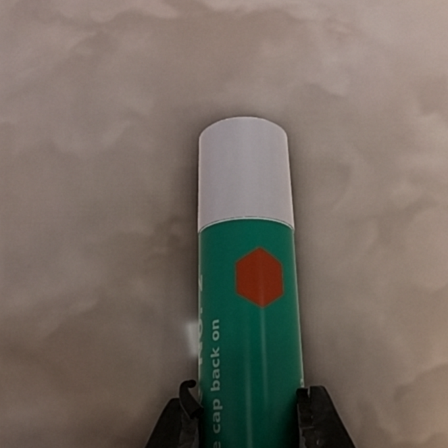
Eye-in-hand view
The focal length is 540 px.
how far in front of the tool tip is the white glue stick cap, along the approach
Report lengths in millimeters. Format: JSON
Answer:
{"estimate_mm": 28}
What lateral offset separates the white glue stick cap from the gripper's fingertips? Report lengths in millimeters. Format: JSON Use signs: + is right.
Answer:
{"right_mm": -3}
